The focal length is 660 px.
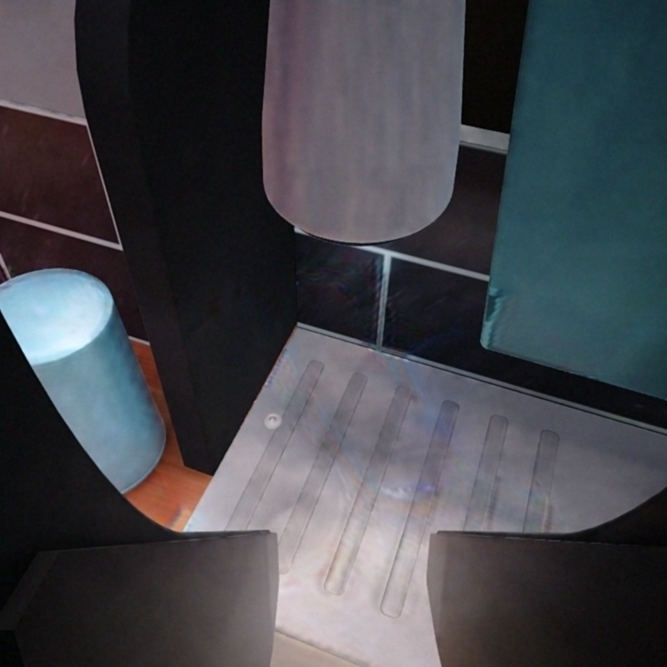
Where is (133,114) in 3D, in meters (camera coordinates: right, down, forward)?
(-0.039, -0.043, 0.129)

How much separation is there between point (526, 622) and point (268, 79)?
0.273 ft

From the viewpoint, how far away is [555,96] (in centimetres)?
13.2

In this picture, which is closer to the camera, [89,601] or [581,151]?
[89,601]

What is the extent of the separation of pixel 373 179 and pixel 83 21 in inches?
2.60

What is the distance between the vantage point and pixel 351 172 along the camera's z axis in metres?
0.102

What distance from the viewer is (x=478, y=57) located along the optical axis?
0.241 meters

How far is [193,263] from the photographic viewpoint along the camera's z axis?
0.169 m

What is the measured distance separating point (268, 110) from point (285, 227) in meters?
0.124

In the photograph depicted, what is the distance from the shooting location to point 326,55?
92 millimetres

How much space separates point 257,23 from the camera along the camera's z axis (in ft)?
0.556

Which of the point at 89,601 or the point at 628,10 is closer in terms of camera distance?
the point at 89,601

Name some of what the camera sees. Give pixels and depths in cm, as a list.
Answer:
- tap spout (335,166): 10.2 cm

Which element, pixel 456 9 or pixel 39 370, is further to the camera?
pixel 39 370

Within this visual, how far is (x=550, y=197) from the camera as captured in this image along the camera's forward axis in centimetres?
15.0

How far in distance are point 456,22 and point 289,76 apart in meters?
0.025

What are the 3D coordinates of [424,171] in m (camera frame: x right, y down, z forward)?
(0.014, -0.026, 0.105)

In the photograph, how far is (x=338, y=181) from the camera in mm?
103
